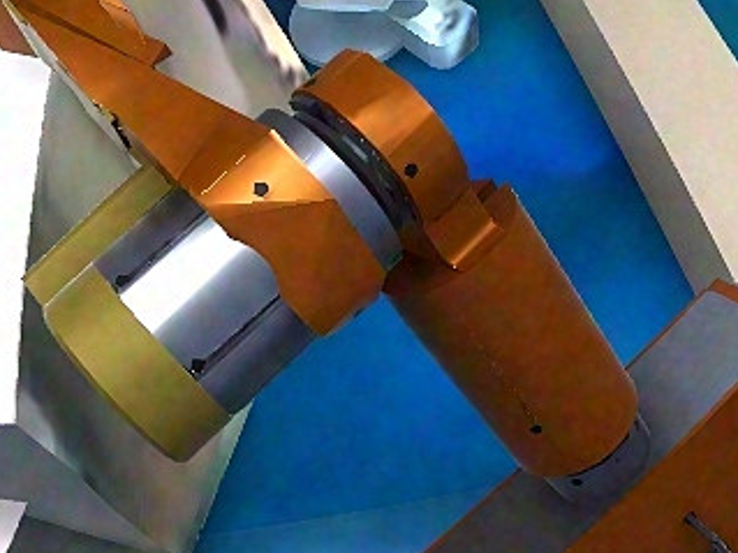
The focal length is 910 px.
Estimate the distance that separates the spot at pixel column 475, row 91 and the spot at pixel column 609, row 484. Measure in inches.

about 13.1 inches

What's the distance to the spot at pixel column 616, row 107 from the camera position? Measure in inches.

about 19.8 inches

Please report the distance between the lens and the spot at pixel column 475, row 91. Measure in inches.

about 21.5 inches

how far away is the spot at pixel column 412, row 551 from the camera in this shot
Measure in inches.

about 16.8 inches

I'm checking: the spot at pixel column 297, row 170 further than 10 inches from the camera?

nope

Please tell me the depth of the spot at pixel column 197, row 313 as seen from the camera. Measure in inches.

about 7.3 inches

